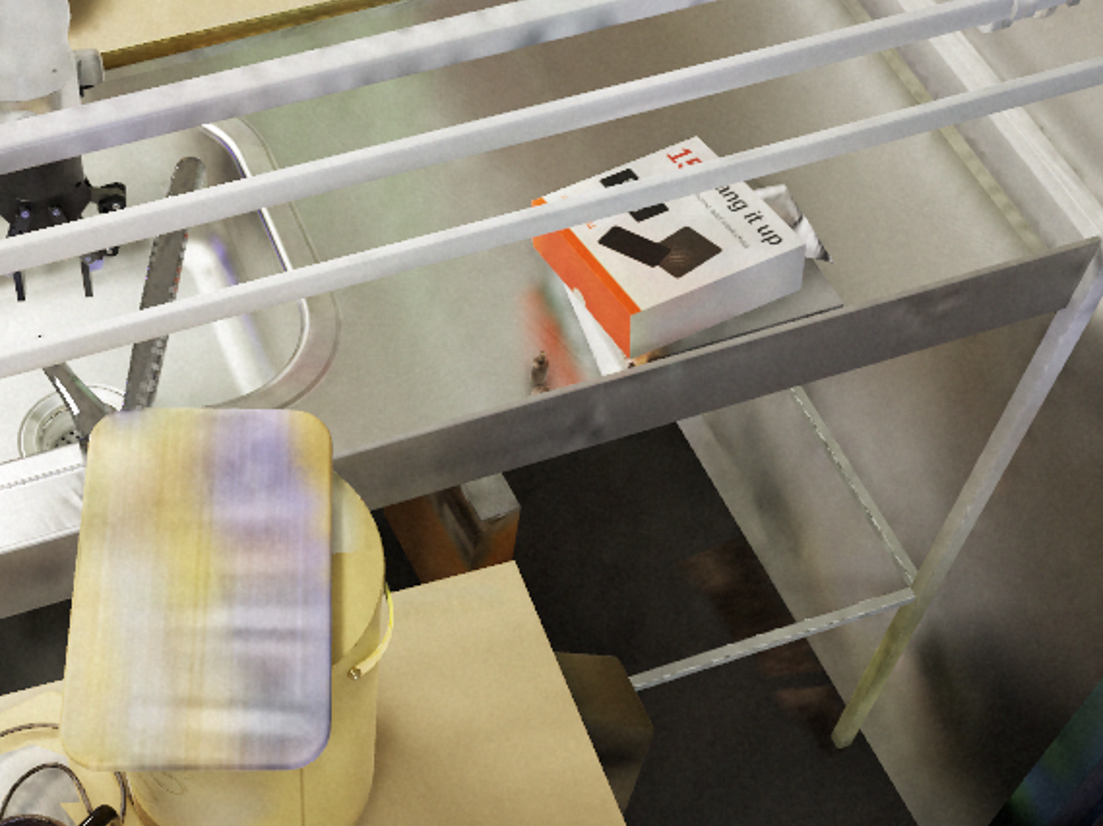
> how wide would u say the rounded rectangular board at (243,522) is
14.9 cm
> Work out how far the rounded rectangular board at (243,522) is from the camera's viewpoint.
104.7 cm
